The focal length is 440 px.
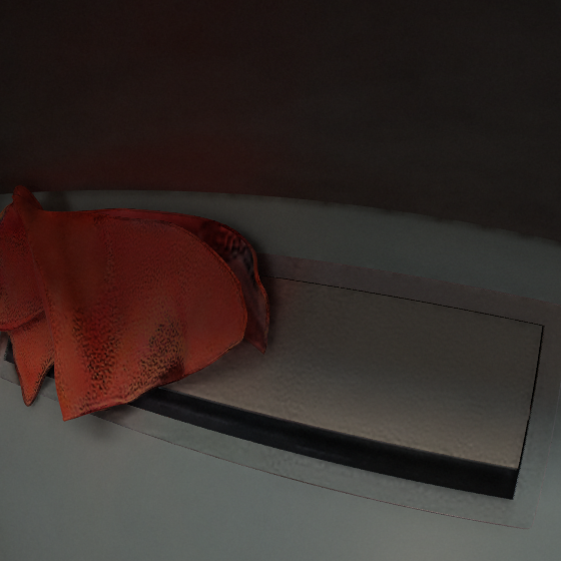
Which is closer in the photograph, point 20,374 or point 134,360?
point 134,360

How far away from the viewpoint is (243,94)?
0.162 m

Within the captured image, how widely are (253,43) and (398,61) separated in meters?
0.046

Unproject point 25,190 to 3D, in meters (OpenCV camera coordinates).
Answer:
(-0.197, -0.075, 0.303)

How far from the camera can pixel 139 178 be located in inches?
10.56

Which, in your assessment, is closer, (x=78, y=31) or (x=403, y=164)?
(x=78, y=31)

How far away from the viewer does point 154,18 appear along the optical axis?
127 millimetres

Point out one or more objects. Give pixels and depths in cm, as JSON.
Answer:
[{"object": "flat rectangular panel", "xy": [441, 397], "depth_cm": 20.6}, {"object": "orange cloth", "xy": [35, 264], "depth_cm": 26.5}]

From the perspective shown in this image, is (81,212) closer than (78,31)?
No

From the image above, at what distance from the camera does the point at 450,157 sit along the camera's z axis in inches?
6.45

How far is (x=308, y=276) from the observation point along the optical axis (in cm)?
25.0

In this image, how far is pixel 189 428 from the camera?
0.243m

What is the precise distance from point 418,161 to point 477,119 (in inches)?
1.60

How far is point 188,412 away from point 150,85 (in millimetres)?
175

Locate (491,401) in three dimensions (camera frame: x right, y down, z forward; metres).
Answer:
(0.105, 0.059, 0.197)

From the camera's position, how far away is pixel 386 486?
0.200 meters

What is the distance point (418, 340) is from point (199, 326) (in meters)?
0.115

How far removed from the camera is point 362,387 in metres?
0.220
